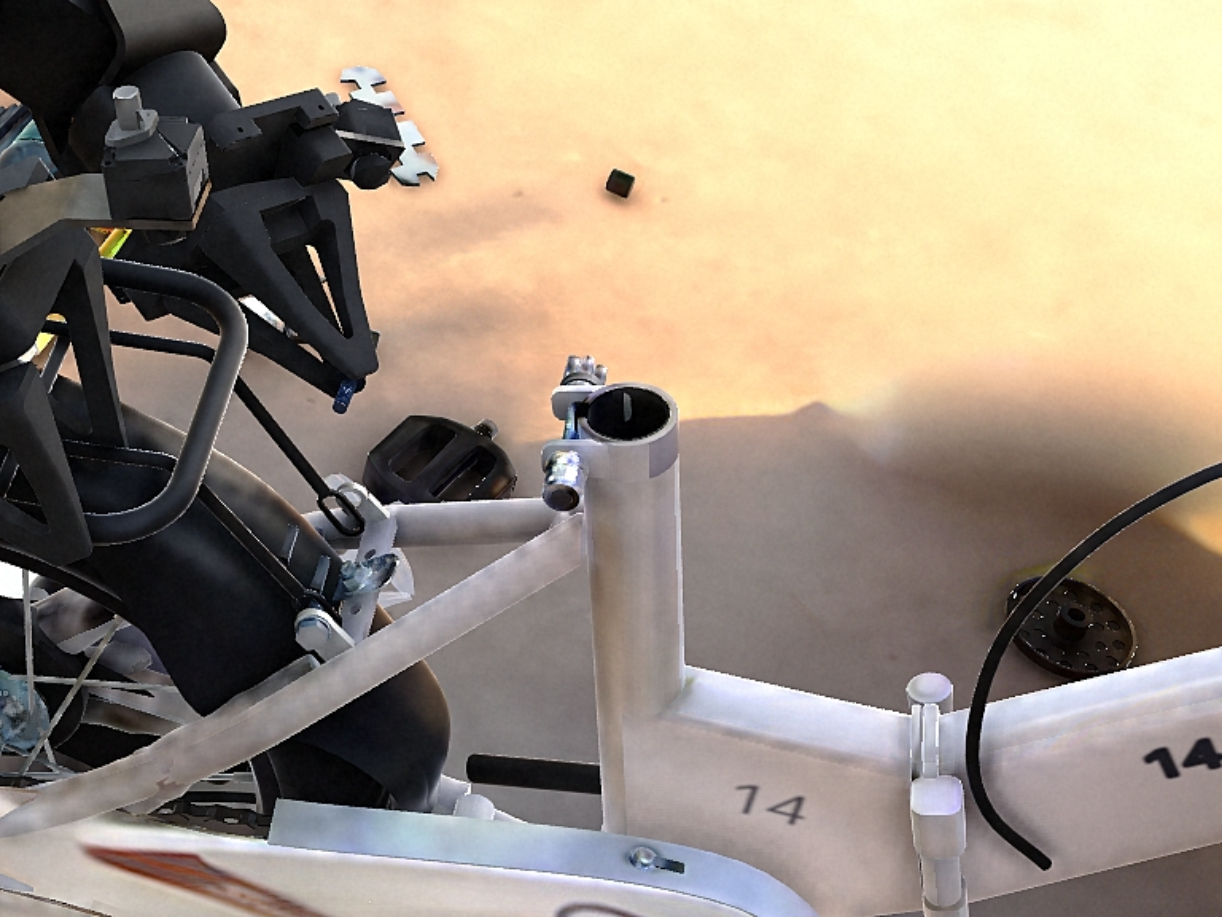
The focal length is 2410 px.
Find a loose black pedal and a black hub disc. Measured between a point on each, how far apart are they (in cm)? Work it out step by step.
Loose black pedal: at (462, 459), depth ≈ 135.6 cm
Black hub disc: at (1081, 634), depth ≈ 135.1 cm
Gap across the image ≈ 36.1 cm
Depth gap = 135.6 − 135.1 = 0.5 cm
Straight-line distance = √(gap across the image² + depth gap²) = √(36.1² + 0.5²) = 36.1 cm
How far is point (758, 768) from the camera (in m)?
0.86
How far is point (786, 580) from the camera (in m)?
1.36
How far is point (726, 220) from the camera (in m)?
1.60
